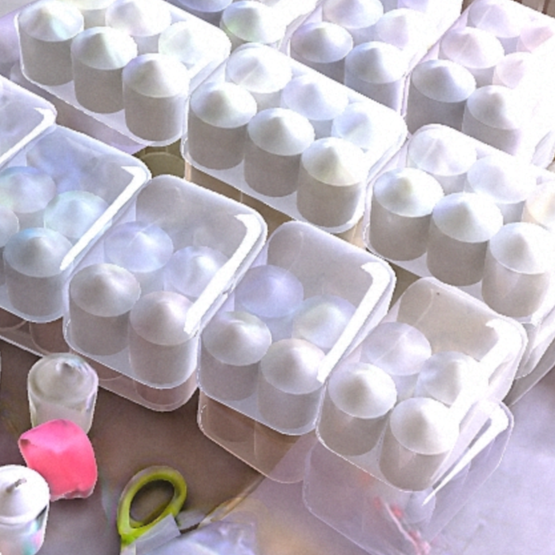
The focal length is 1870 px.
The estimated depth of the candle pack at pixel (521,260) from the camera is 100 cm.
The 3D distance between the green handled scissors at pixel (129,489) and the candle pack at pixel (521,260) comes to 25 cm.
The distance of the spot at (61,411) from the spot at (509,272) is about 26 cm.
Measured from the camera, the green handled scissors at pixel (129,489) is 103 cm away.
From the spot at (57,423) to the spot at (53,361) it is 4 cm.
